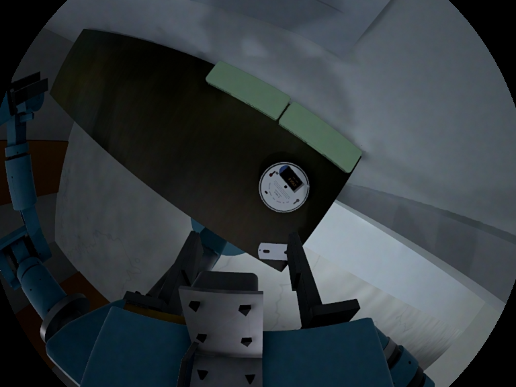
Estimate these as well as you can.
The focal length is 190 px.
Self-check: in my camera frame, up or down to aim at the light grey mounting plate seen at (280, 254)? -> down
In a straight line, how far is the black battery seen at (296, 182) from the fingertips, in mm? Just the number. -> 242
Give the horizontal offset in the image from the fingertips to the light grey mounting plate. Answer in mm. Just the number. Use signs: + is right. -> +65
How far do the fingertips need to slide left or right to match up with the white smoke detector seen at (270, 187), in mm? Just the number. Count right as positive. -> +36
Tell me the gap between the fingertips and the green plastic box seen at (238, 78). Answer in mm. Just the number. -> 344
Up or down from the gripper's aim in the wrist cam: how far to the spot at pixel (367, 16), in mm? Just the number. Count up as positive. -> +188
gripper pushed 88 millimetres where it points... still short of the white smoke detector? True or false? -> true
How far is the spot at pixel (335, 14) from the end of the gripper fingers, in mm? Just the number. -> 211
